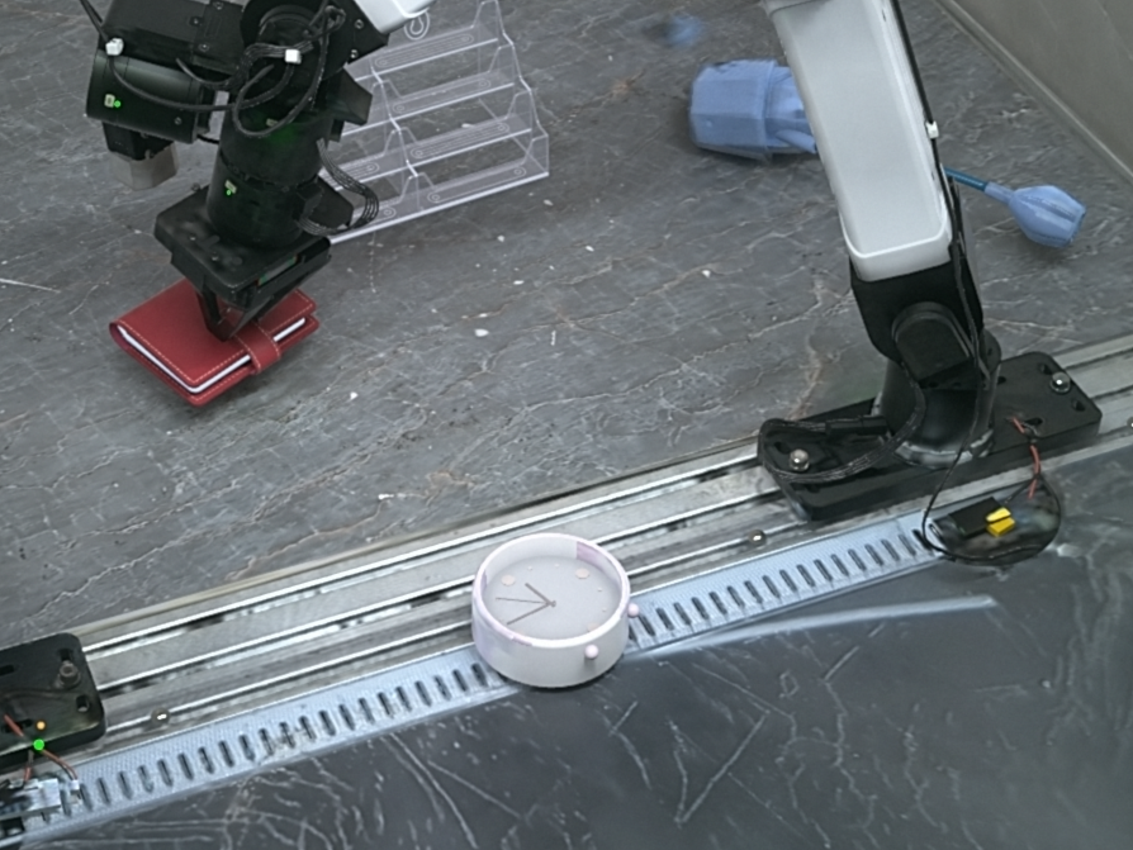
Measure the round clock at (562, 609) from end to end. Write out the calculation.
Actual size ~ 8.9 cm
Endpoints: (472, 609), (639, 609)
Size in pixels = 639 - 472 = 167 px
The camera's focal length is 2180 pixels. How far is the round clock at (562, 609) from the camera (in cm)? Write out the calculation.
Distance = focal length * actual size / size in pixels = 2180 * 8.9 / 167 = 116.2 cm
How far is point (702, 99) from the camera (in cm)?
148.3
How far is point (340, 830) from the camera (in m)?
1.098
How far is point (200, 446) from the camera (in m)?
1.306
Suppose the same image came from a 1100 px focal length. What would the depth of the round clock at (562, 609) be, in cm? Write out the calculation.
Distance = focal length * actual size / size in pixels = 1100 * 8.9 / 167 = 58.6 cm
